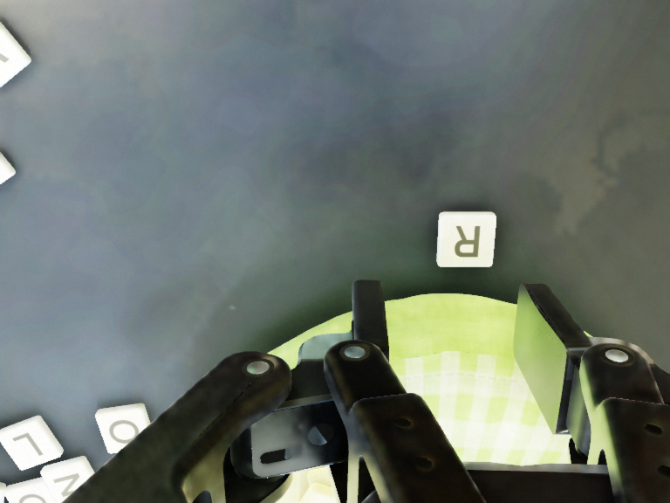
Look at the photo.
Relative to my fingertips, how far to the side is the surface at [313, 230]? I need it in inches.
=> Best guess: 1.5 in left.
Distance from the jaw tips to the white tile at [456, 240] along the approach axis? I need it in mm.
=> About 47 mm along the axis.
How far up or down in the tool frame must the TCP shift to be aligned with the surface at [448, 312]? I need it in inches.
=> You'd move 0.5 in down.
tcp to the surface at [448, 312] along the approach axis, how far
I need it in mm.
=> The surface at [448, 312] is 27 mm ahead.
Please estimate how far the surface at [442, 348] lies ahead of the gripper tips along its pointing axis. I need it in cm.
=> That'd be 1.4 cm.
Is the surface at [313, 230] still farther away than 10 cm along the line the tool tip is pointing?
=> No.
